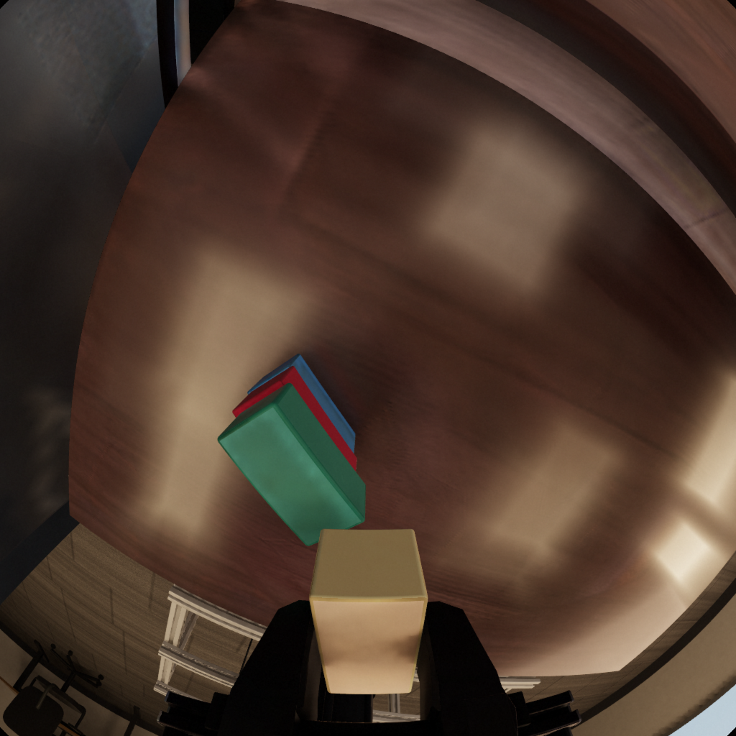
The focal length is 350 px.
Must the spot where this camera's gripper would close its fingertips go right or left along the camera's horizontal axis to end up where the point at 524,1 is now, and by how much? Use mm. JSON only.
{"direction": "right", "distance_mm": 47}

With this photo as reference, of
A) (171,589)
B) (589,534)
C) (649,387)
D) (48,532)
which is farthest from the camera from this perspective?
(48,532)

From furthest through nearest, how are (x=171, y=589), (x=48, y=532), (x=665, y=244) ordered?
(x=48, y=532), (x=171, y=589), (x=665, y=244)

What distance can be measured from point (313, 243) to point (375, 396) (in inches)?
3.70

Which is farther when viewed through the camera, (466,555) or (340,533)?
(466,555)

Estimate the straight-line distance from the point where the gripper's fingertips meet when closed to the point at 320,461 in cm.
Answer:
5.8

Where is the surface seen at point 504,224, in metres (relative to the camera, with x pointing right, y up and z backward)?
(0.077, 0.082, -0.180)

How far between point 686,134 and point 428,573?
30.3 cm

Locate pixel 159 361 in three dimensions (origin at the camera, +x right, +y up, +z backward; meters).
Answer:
(-0.136, 0.004, -0.203)

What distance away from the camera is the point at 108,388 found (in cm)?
20.8

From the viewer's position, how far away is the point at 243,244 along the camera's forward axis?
0.608 feet

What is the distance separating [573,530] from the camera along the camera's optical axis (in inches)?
9.16

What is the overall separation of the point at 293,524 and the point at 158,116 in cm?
52.9

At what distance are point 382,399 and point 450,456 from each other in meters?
0.06

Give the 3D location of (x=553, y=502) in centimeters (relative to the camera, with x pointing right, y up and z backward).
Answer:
(13.8, -10.0, -22.5)

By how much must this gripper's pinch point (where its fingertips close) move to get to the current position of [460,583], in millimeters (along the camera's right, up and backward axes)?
(75, -101, -156)

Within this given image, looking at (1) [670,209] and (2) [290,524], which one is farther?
(1) [670,209]

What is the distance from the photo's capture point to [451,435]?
0.21m

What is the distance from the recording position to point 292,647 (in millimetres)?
67

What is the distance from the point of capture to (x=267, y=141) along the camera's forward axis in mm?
170

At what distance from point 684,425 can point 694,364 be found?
5.3cm

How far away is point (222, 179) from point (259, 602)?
328 millimetres

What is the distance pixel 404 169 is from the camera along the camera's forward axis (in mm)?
174

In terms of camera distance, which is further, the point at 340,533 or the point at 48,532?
the point at 48,532

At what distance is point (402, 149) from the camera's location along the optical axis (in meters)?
0.17

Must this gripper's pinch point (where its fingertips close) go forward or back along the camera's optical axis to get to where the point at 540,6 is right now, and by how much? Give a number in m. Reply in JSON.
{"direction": "back", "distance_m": 0.033}

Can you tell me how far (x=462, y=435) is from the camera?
0.21m
